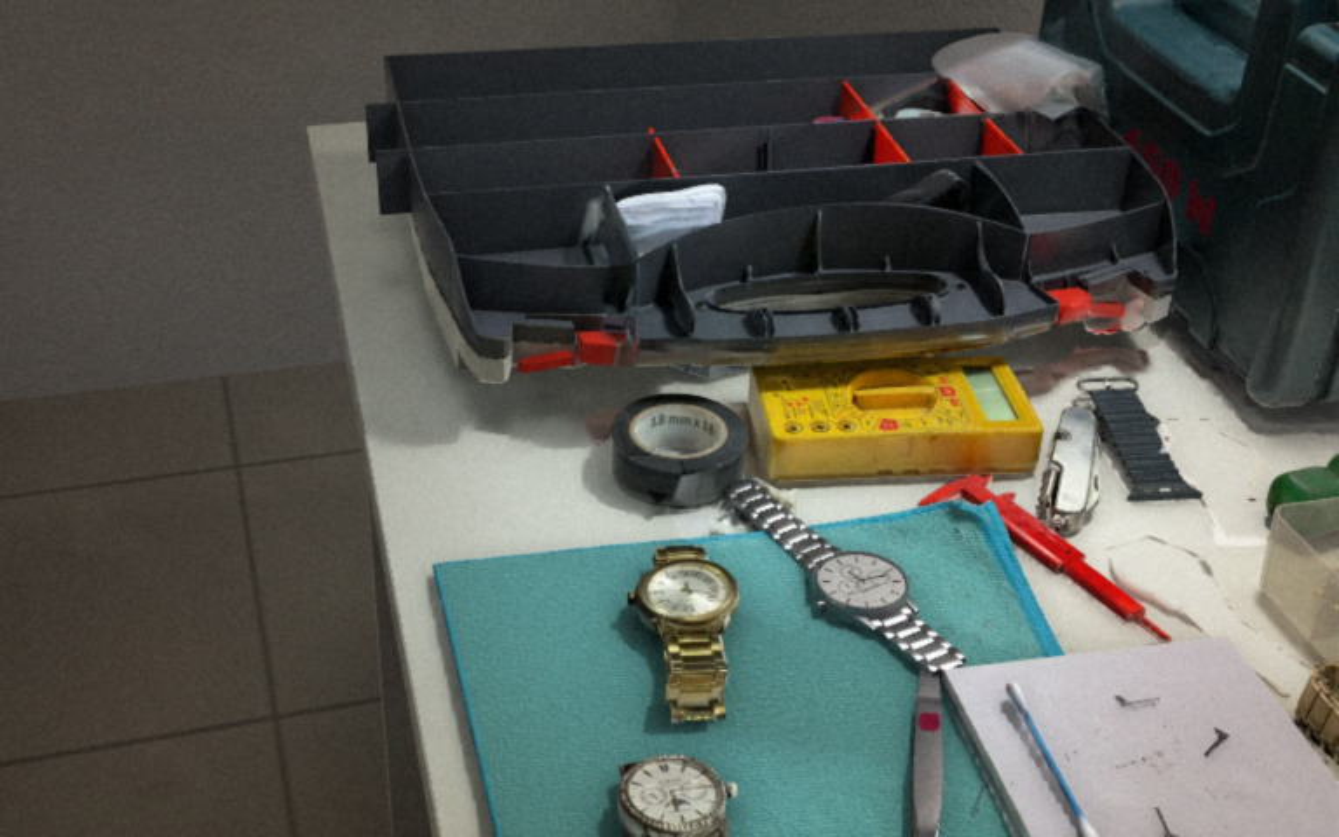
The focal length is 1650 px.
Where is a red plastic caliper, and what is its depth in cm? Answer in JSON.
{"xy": [1092, 583], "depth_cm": 68.0}
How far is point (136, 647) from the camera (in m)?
1.73
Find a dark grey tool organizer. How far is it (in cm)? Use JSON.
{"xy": [555, 164], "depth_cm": 84.3}
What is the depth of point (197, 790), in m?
1.57
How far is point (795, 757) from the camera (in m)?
0.59
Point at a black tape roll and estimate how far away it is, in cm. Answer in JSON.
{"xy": [651, 475], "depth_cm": 71.2}
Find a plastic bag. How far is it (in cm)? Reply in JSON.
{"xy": [1008, 63], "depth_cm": 91.6}
